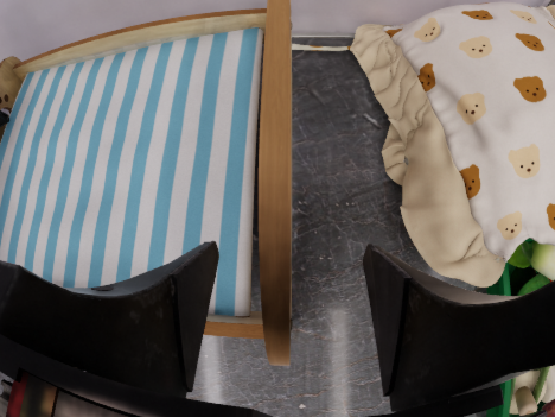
- For this image, determine the depth of the spot at (154, 386).
- 7.8 centimeters
- Please give distance of the spot at (256, 109) from the white bear print pillow at pixel (476, 132).
- 24.0 centimeters
- How far does the white bear print pillow at pixel (476, 132) lie from the point of view of this shot?
- 26.1 centimeters
- Quick one: depth of the spot at (295, 162)?
- 38.8 centimeters
- Depth reading at the spot at (363, 406)?
- 30.9 centimeters
- i need the depth for the spot at (480, 416)
- 28.6 centimeters
- What is the depth value of the spot at (408, 157)?
- 35.3 centimeters
- Are the camera and the spot at (142, 57) separated by more than 18 centimeters? Yes or no?
- yes
